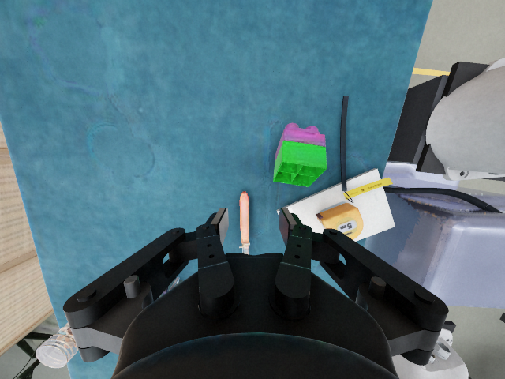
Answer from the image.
* **TCP aim correction toward the ladle at <246, 227>:** 1.3 centimeters to the left and 7.8 centimeters down
* **TCP aim correction toward the purple toy block at <316, 140>:** 8.9 centimeters to the right and 7.7 centimeters up
* **TCP aim correction toward the green toy block at <287, 170>:** 5.1 centimeters to the right and 3.3 centimeters up
* **TCP aim correction toward the surface at <278, 1>:** 3.7 centimeters to the right and 27.7 centimeters up
